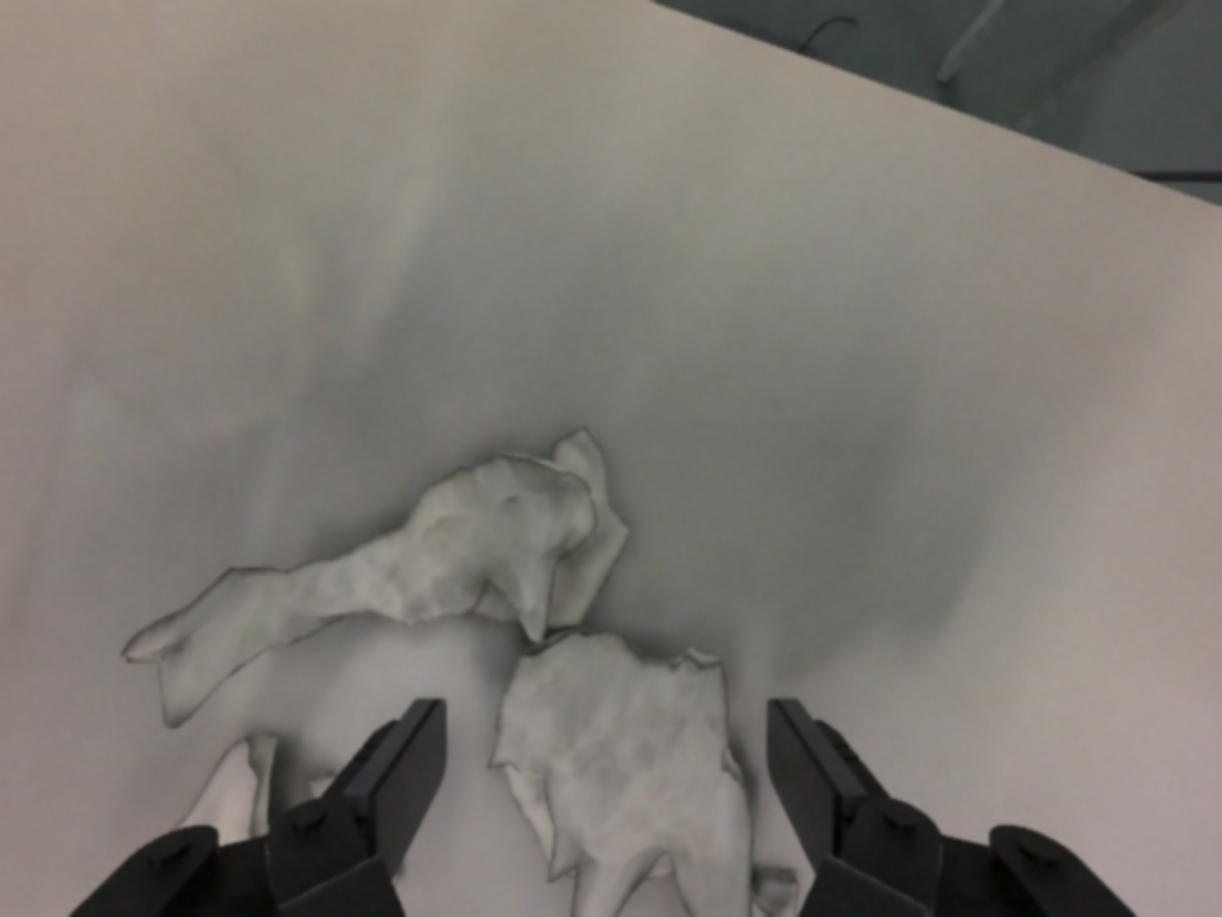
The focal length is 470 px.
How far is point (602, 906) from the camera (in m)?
0.13
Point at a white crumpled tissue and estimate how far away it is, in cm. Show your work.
Location: (587, 700)
Endpoints: (502, 771), (740, 771)
Size in pixels = 740 - 502 = 238 px
Real size: about 7.4 cm
Distance = focal length * real size / size in pixels = 470 * 7.4 / 238 = 14.6 cm
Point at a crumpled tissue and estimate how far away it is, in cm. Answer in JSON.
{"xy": [547, 560], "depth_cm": 13.6}
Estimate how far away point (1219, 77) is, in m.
0.88
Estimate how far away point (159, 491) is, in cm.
15.0
